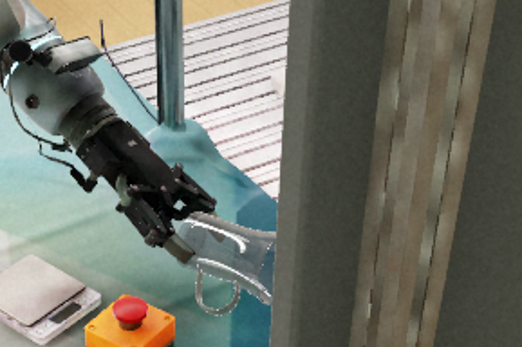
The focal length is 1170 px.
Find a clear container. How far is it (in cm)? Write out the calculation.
Pixel: (214, 239)
Edge pixels: (222, 315), (227, 222)
Size in pixels = sqrt((227 - 222)^2 + (315 - 222)^2) = 93 px
Physical size ≈ 11.3 cm
Depth = focal length * physical size / size in pixels = 1170 * 11.3 / 93 = 142.2 cm
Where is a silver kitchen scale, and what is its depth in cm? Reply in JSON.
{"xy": [40, 304], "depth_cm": 142.3}
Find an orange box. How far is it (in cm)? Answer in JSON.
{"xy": [149, 337], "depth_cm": 132.1}
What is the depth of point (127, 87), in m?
1.85
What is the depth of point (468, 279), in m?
0.63
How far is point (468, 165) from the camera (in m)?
0.57
